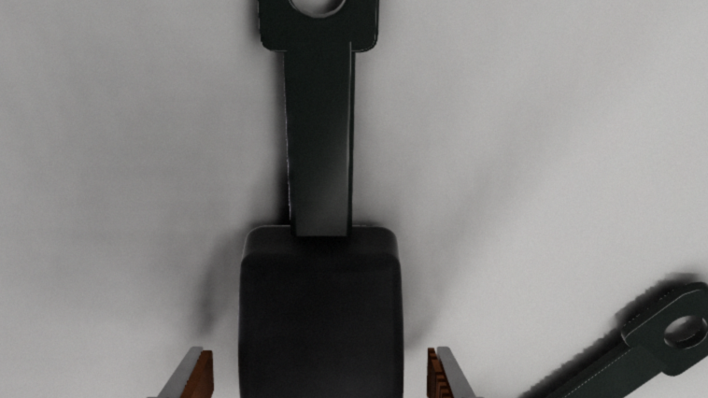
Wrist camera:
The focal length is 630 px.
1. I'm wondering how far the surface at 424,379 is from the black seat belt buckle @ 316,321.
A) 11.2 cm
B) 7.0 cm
B)
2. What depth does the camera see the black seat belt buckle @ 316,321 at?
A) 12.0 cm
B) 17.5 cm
B)
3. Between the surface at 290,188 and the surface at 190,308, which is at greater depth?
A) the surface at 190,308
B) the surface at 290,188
A)
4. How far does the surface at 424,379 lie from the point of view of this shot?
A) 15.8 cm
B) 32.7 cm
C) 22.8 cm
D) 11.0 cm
C)
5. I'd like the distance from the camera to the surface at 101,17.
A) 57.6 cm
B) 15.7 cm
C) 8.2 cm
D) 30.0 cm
B)
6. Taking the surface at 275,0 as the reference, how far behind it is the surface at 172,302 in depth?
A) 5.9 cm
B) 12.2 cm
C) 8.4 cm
A)
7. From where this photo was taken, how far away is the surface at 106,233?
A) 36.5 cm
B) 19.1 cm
B)
